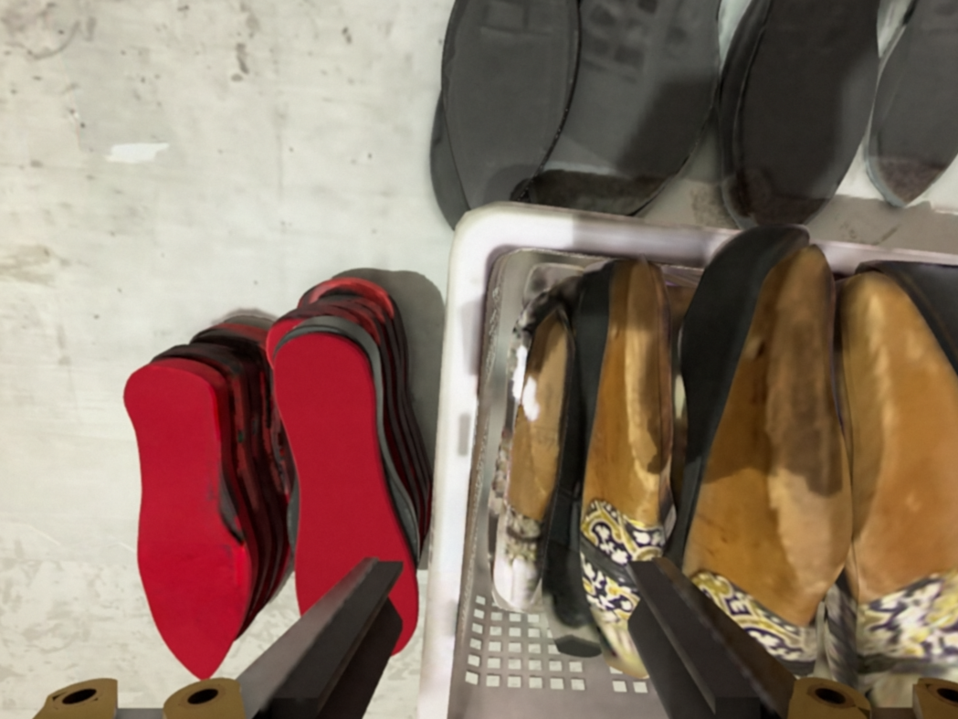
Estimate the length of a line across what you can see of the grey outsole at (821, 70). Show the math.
Real span ≈ 8.3 cm
Edge pixels: (751, 55), (876, 82)
Apparent span = √((876 - 751)² + (82 - 55)²) = 128 px
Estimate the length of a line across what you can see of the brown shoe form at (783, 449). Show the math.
Real span ≈ 6.3 cm
Edge pixels: (686, 442), (846, 455)
Apparent span = √((846 - 686)² + (455 - 442)²) = 161 px
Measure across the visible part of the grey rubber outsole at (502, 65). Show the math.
Real span ≈ 8.2 cm
Edge pixels: (441, 65), (577, 66)
Apparent span = √((577 - 441)² + (66 - 65)²) = 136 px
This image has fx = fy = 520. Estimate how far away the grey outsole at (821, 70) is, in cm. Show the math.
Depth = focal length × real span / apparent span = 520 × 8.3 / 128 = 33.7 cm
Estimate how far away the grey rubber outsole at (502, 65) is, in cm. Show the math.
Depth = focal length × real span / apparent span = 520 × 8.2 / 136 = 31.4 cm
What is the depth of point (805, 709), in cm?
7.4
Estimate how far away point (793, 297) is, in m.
0.17
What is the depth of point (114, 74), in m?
0.33
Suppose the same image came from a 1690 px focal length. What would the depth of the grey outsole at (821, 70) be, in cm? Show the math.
Depth = focal length × real span / apparent span = 1690 × 8.3 / 128 = 109.6 cm
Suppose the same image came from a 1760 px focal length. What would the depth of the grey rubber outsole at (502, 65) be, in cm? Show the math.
Depth = focal length × real span / apparent span = 1760 × 8.2 / 136 = 106.1 cm
